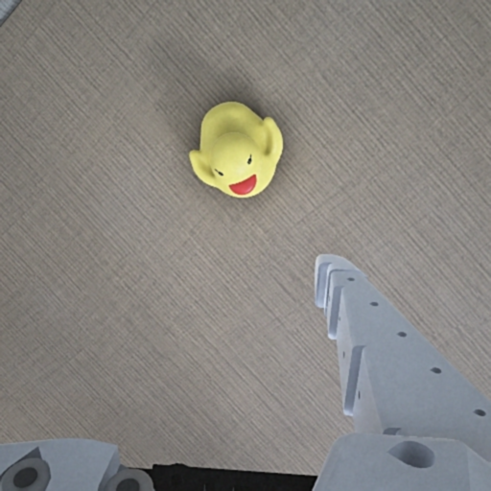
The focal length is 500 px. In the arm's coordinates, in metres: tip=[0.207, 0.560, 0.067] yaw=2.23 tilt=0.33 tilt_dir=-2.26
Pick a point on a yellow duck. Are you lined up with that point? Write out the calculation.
Yellow duck: at (252, 144)
Going straight down, the gripper lands at: (281, 218)
Offset right in the picture ~ -0.011 m
Offset up in the picture ~ 0.027 m
Picture right, in the arm's axes = (cos(yaw), sin(yaw)) = (cos(2.23), sin(2.23)) = (-0.612, 0.790)
Picture up, in the arm's axes = (-sin(yaw), cos(yaw)) = (-0.790, -0.612)
Move = offset right * picture right + offset up * picture up = -0.011 * (-0.612, 0.790) + 0.027 * (-0.790, -0.612) = (-0.015, -0.025) m
Target = tip + move = (0.207, 0.560) + (-0.015, -0.025) = (0.192, 0.535) m
Distance to move = sqrt((-0.015)**2 + (-0.025)**2) = 0.029 m
Lined up (within 0.02 m)? 0.029 >= 0.02, so no
